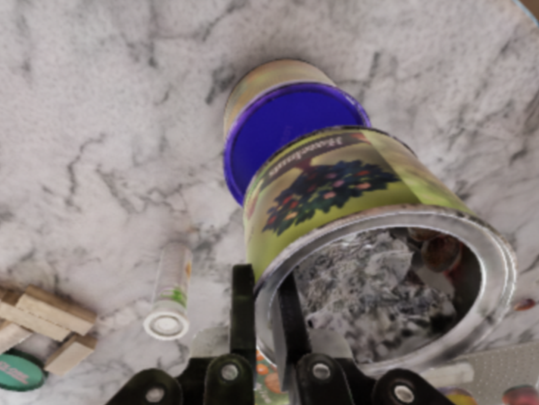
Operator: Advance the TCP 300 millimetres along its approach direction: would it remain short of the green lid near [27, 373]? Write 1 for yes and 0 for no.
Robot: 0
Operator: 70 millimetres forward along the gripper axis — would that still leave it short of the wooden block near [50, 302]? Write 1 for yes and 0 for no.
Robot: 1
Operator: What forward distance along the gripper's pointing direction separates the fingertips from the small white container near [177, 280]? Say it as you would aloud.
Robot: One hundred eleven millimetres.
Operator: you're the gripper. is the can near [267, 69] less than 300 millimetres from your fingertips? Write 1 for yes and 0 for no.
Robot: 1
